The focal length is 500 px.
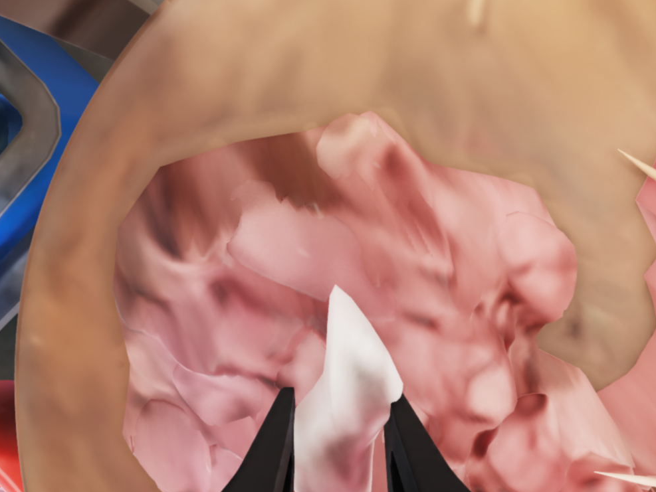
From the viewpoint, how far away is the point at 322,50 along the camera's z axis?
0.180 metres

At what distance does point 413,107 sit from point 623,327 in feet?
0.368

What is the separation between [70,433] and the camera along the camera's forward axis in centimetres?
21.4

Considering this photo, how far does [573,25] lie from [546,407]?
133mm

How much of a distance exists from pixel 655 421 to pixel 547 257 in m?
0.068

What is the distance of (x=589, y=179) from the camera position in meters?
0.177

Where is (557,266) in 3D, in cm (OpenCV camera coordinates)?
(7.8, 0.7, 16.8)

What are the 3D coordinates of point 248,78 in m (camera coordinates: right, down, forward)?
(-0.029, -0.062, 0.184)

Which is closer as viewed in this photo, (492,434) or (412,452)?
(412,452)

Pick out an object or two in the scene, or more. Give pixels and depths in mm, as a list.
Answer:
- meat slice (292, 249): 158 mm
- meat scrap (345, 419): 117 mm

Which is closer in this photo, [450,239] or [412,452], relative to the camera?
[412,452]

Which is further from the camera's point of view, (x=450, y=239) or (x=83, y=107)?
(x=83, y=107)

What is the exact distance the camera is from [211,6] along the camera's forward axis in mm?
181

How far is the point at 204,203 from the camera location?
6.65 inches

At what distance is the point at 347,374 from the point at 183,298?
0.251 ft

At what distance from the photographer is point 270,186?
0.552 ft

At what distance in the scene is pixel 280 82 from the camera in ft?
0.600

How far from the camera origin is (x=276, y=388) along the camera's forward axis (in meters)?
0.159
